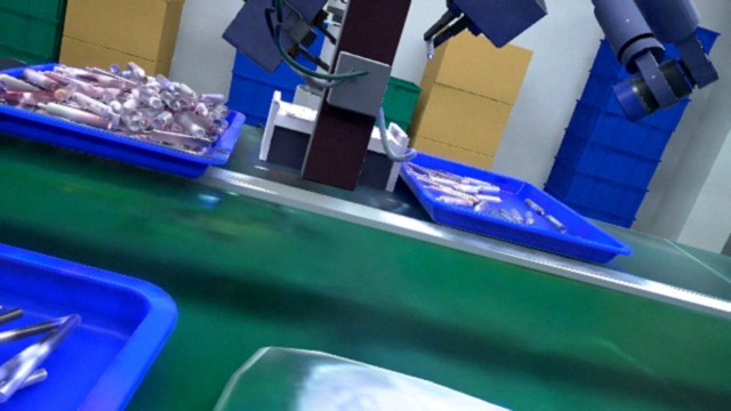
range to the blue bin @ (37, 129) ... 51.4 cm
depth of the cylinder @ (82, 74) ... 62.4 cm
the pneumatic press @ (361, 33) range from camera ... 66.7 cm
